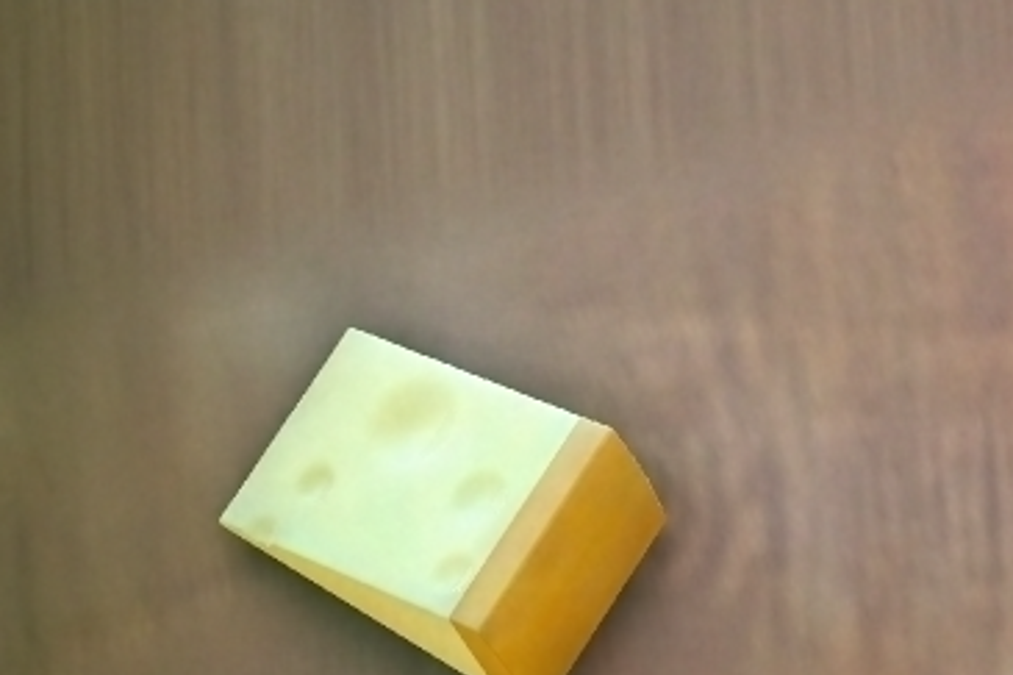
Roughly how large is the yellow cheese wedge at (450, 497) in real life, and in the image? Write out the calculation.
Actual size: about 5.7 cm
Edge pixels: (297, 403), (615, 599)
Size in pixels = sqrt((615 - 297)^2 + (599 - 403)^2) = 374 px
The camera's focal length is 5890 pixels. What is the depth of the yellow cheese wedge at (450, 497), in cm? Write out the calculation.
Distance = focal length * actual size / size in pixels = 5890 * 5.7 / 374 = 89.8 cm
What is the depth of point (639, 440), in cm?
89.6
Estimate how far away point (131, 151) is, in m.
0.904
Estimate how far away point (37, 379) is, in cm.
89.4
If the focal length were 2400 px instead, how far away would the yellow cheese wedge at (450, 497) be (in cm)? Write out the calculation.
Distance = focal length * actual size / size in pixels = 2400 * 5.7 / 374 = 36.6 cm
